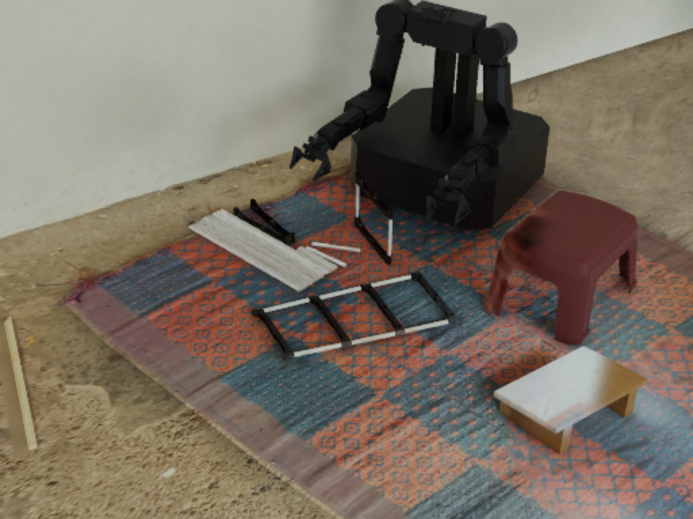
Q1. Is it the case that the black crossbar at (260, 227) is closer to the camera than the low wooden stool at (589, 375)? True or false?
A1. False.

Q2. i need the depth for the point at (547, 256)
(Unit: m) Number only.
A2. 3.87

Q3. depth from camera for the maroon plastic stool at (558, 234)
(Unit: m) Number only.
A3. 3.96

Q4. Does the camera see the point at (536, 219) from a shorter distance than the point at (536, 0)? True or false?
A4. True.

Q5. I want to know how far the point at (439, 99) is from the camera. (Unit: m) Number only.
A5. 4.58

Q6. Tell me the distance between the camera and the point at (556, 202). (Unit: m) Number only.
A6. 4.13

